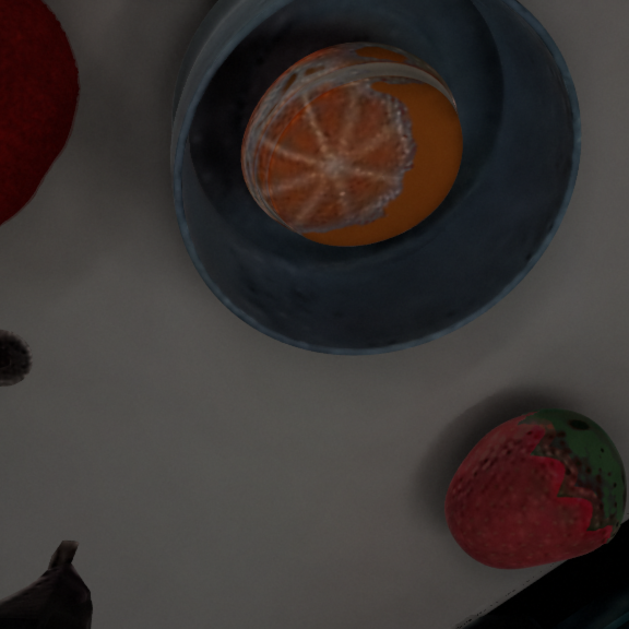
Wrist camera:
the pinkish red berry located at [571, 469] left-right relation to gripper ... Right.
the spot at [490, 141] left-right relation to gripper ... Right.
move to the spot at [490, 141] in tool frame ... Right by 6.8cm / up by 7.9cm / forward by 22.3cm.
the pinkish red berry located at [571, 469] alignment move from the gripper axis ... Right by 9.8cm / down by 2.6cm.
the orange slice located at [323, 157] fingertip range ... 18.8cm.
